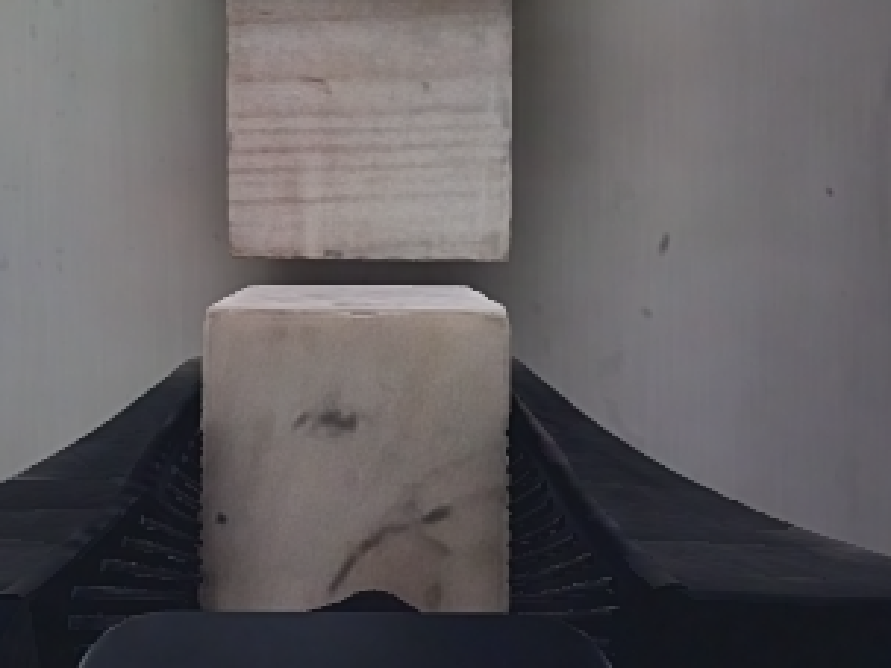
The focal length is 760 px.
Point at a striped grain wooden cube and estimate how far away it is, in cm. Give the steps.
Pixel: (389, 169)
Opposite edges: (227, 120), (510, 120)
Size in the image = 510 - 227 = 283 px
True size ≈ 5.0 cm
Depth = focal length * true size / size in the image = 760 * 5.0 / 283 = 13.4 cm
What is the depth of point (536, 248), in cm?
18.4
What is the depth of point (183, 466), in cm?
8.9
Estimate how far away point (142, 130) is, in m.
0.185
